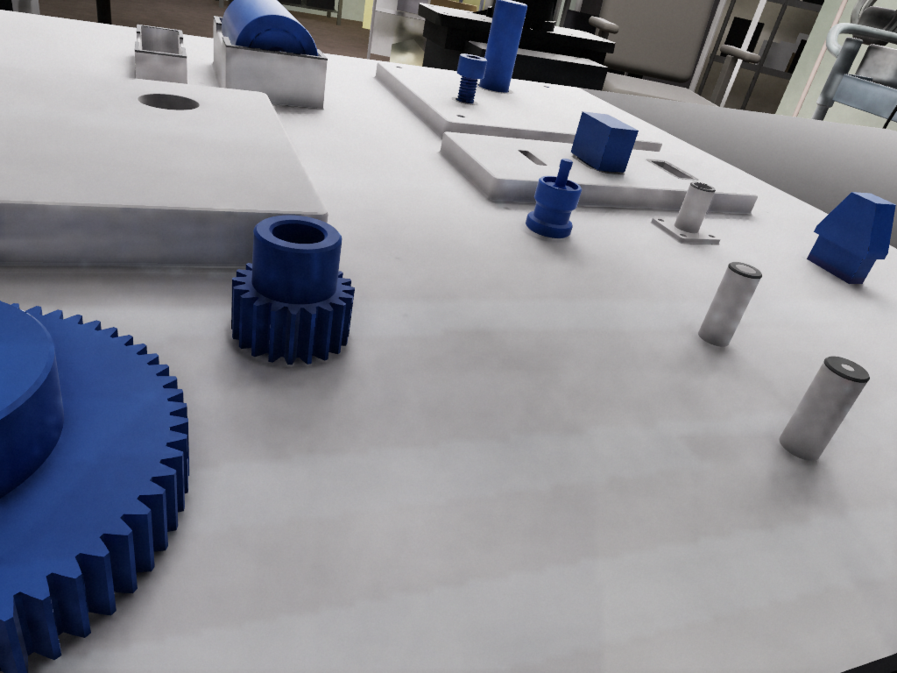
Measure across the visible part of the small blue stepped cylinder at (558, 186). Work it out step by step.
Actual size ≈ 2.3 cm
Endpoints: (546, 236), (565, 158)
Apparent size = √((565 - 546)² + (236 - 158)²) = 80 px
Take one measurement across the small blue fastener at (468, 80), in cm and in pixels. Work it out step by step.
Actual size ≈ 2.1 cm
Endpoints: (465, 103), (473, 55)
Apparent size = √((473 - 465)² + (103 - 55)²) = 49 px
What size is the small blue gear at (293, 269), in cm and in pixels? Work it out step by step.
Actual size ≈ 2.7 cm
Endpoints: (290, 364), (295, 215)
Apparent size = √((295 - 290)² + (364 - 215)²) = 149 px
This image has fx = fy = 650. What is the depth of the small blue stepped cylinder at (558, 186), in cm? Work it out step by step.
Distance from the camera = focal length · actual size / apparent size = 650 · 2.3 / 80 = 18.7 cm
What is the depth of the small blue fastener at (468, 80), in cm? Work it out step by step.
Distance from the camera = focal length · actual size / apparent size = 650 · 2.1 / 49 = 27.9 cm
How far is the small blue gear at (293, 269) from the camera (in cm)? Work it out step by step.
Distance from the camera = focal length · actual size / apparent size = 650 · 2.7 / 149 = 11.8 cm
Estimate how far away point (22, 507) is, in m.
0.071
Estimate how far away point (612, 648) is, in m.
0.081
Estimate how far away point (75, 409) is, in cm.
8.5
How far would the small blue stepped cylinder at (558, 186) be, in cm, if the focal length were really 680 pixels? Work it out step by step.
Distance from the camera = focal length · actual size / apparent size = 680 · 2.3 / 80 = 19.5 cm
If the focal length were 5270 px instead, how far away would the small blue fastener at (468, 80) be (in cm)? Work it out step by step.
Distance from the camera = focal length · actual size / apparent size = 5270 · 2.1 / 49 = 225.9 cm
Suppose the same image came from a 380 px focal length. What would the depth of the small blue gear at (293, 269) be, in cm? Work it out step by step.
Distance from the camera = focal length · actual size / apparent size = 380 · 2.7 / 149 = 6.9 cm
